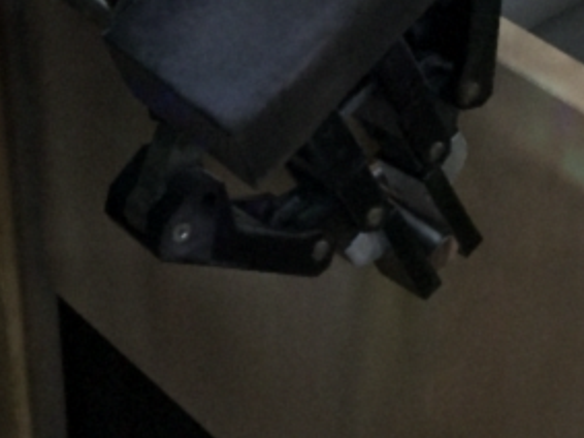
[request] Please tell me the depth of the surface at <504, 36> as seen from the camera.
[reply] Approximately 46.1 cm
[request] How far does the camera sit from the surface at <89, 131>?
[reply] Approximately 66.1 cm
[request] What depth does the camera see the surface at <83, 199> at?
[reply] Approximately 69.3 cm
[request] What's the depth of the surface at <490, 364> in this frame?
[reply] Approximately 51.8 cm
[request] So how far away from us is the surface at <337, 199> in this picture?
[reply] Approximately 41.8 cm
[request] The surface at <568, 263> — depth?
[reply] Approximately 46.7 cm
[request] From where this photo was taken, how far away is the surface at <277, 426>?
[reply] Approximately 64.7 cm
